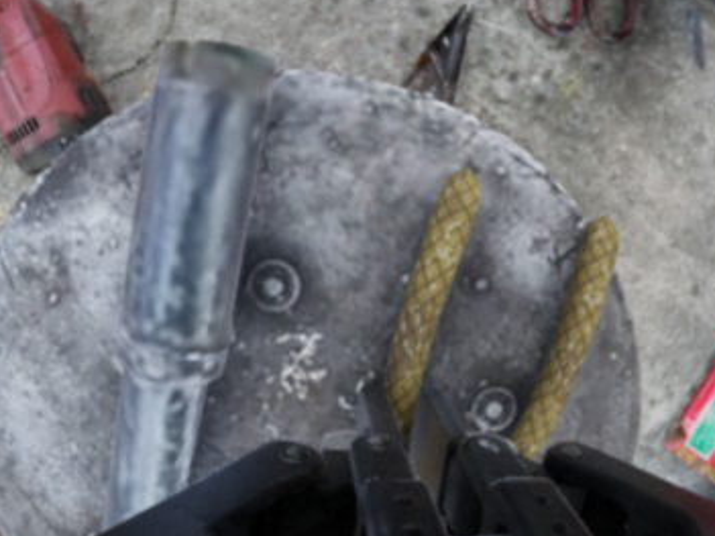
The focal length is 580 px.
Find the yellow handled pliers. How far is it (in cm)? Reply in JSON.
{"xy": [436, 259], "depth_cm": 14.1}
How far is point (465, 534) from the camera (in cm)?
12.2
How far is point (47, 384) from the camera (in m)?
0.17
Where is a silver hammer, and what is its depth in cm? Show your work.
Position in the image: (170, 363)
Endpoints: (124, 279), (236, 297)
Size in pixels = √((236 - 124)² + (297 - 279)²) = 113 px
Actual size ≈ 2.8 cm
Depth = focal length × actual size / size in pixels = 580 × 2.8 / 113 = 14.4 cm
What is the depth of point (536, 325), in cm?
16.3
